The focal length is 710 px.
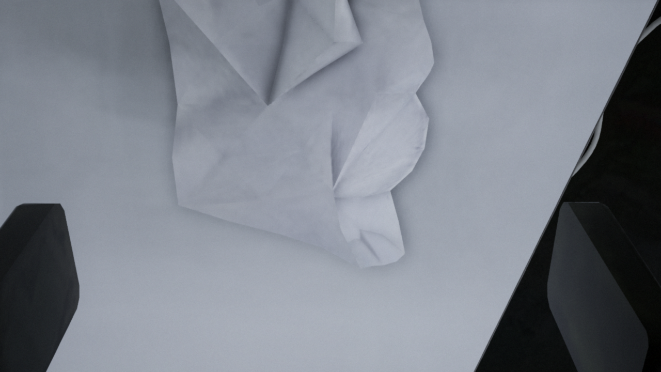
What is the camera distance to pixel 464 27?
19.0 cm

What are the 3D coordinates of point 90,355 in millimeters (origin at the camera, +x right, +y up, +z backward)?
(-83, -59, -247)

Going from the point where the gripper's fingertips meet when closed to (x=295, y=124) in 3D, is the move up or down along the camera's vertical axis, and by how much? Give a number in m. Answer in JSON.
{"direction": "up", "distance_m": 0.020}

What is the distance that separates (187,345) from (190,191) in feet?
0.289

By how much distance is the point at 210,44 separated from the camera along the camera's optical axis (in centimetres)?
15.7

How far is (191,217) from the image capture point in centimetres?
22.0

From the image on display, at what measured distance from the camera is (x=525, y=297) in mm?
1297

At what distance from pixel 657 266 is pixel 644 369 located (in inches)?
51.03

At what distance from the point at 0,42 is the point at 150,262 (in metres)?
0.079

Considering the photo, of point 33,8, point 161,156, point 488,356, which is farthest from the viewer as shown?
point 488,356

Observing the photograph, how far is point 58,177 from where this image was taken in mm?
213

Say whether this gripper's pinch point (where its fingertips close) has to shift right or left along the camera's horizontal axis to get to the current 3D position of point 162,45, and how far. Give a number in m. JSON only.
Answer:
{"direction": "left", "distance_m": 0.043}

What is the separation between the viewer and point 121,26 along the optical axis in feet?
0.625

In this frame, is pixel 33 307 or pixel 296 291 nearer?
pixel 33 307

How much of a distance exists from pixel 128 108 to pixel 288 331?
0.302 feet

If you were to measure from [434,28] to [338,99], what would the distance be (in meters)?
0.043

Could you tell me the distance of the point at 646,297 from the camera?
9.6cm

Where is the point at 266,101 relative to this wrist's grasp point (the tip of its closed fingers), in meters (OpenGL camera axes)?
(-0.012, 0.025, -0.025)

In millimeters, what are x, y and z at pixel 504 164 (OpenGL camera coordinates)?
(51, 6, -210)

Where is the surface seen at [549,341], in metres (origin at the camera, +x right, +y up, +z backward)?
(0.415, -0.295, -1.348)

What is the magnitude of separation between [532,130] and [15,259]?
0.147 meters

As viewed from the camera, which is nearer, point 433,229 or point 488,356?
point 433,229

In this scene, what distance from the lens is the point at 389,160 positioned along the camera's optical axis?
0.185 m

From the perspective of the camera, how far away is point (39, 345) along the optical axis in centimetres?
11.3

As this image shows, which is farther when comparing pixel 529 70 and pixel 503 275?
pixel 503 275

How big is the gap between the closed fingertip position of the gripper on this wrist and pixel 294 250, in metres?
0.088

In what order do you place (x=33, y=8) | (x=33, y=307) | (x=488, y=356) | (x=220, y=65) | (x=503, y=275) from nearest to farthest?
(x=33, y=307) < (x=220, y=65) < (x=33, y=8) < (x=503, y=275) < (x=488, y=356)
